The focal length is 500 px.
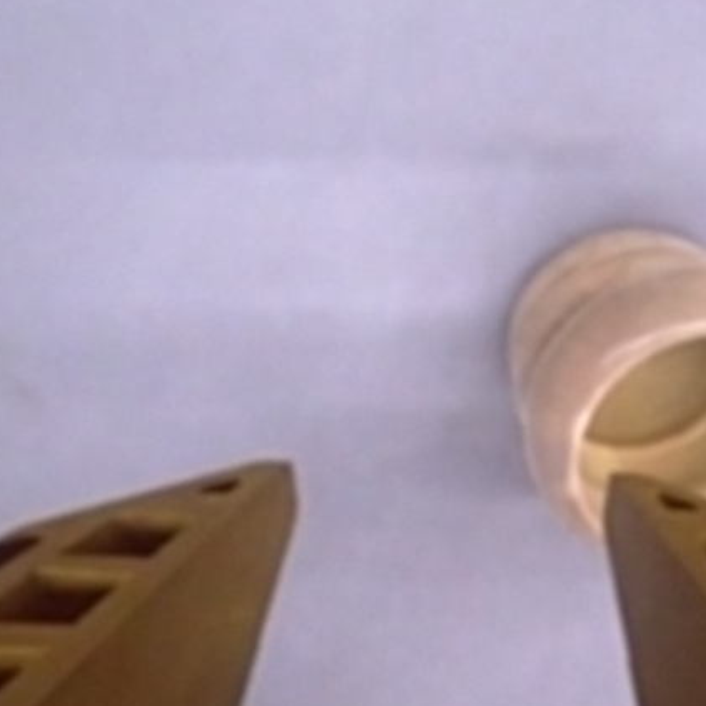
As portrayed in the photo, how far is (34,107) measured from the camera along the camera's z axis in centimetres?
23.6

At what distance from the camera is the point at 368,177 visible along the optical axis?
0.694 feet

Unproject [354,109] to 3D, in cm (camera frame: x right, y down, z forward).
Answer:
(0.7, -10.5, 20.1)

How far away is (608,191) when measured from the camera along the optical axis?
0.186m

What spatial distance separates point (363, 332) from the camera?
24.4cm

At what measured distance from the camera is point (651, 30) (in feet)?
0.514

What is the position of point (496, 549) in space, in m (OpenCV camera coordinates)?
(0.090, 0.106, 0.280)

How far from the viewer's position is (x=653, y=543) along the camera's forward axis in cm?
6.5

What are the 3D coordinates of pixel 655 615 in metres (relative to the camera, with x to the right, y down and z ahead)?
(0.044, 0.036, 0.065)

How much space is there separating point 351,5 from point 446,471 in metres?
0.221

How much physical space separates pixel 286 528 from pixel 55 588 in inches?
1.44

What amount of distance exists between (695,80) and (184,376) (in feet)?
0.887

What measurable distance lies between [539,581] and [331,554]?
4.68 inches

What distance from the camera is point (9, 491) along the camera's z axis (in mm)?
333

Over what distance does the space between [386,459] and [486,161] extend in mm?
159

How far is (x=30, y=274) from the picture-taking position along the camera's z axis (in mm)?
272

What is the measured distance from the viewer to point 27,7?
21.9 cm
